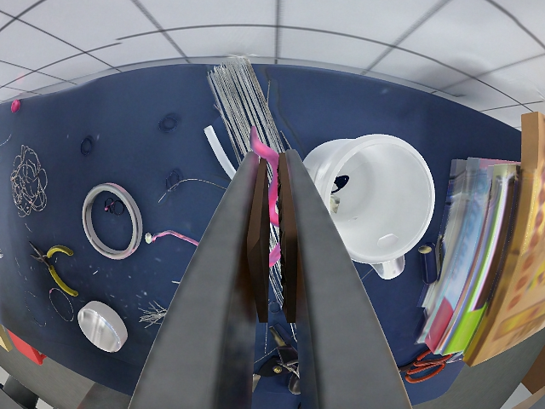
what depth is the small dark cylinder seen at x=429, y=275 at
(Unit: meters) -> approx. 0.244m
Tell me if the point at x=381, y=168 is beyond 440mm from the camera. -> no
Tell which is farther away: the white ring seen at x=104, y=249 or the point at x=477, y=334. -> the white ring seen at x=104, y=249
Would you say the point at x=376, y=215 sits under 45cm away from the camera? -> yes
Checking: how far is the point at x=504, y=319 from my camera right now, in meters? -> approx. 0.155m
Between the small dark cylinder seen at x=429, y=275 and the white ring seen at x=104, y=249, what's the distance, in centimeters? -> approx. 39.8cm
